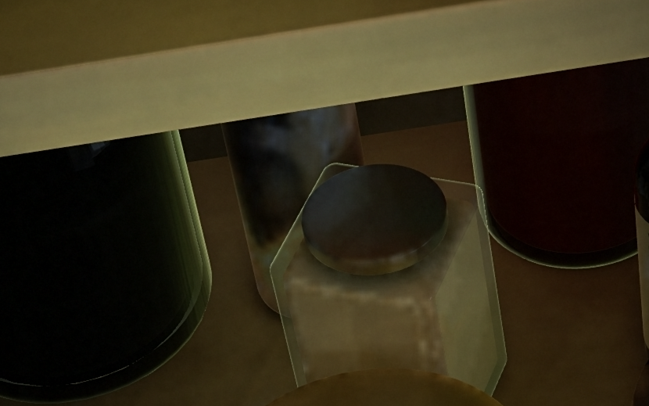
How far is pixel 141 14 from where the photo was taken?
0.42 meters

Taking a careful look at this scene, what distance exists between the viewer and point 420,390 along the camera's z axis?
0.58 m

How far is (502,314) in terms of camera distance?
0.69 meters

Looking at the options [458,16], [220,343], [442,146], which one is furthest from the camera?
[442,146]

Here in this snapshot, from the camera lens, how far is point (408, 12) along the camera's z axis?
407mm

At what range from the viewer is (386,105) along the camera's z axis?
76.2 centimetres

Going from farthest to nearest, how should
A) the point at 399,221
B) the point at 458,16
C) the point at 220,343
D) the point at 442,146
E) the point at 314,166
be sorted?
the point at 442,146, the point at 220,343, the point at 314,166, the point at 399,221, the point at 458,16

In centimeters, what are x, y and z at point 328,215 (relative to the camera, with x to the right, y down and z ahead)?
(0.1, 0.4, 62.0)

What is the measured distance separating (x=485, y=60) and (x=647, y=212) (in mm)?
214

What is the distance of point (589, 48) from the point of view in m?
0.41

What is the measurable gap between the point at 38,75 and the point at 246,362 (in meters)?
0.29

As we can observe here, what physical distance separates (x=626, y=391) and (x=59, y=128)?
29.0 centimetres

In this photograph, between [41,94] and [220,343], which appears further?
[220,343]

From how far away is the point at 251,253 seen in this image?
697mm

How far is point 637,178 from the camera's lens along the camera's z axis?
61.6 centimetres

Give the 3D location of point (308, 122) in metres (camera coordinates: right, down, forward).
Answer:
(-0.005, -0.024, 0.647)

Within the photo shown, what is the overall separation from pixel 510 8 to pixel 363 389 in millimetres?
194

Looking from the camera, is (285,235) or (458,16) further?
(285,235)

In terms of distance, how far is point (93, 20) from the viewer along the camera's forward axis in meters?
0.42

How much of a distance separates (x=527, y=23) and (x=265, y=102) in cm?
5.3

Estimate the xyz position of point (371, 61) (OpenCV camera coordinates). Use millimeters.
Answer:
(9, -27, 413)

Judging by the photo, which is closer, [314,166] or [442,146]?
[314,166]

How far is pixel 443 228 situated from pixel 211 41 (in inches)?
8.46
